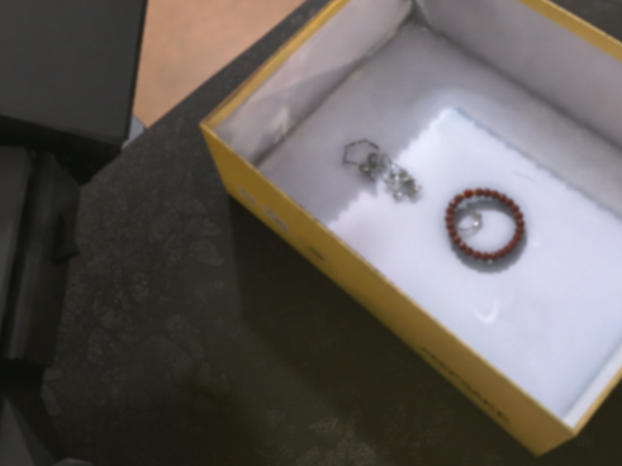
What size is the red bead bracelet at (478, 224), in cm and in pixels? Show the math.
Real size ≈ 6.1 cm
Endpoints: (444, 220), (524, 230)
Apparent size = √((524 − 444)² + (230 − 220)²) = 81 px
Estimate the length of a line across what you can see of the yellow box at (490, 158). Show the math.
Real size ≈ 26.5 cm
Endpoints: (364, 306), (601, 31)
Apparent size = √((601 − 364)² + (306 − 31)²) = 363 px
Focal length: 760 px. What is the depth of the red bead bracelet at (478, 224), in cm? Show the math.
Distance from the camera = focal length × real size / apparent size = 760 × 6.1 / 81 = 57.2 cm
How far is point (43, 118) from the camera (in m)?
0.349
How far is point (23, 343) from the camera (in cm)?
34.6
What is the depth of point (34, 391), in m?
0.382
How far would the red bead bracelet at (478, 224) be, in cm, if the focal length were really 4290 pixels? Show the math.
Distance from the camera = focal length × real size / apparent size = 4290 × 6.1 / 81 = 323.1 cm
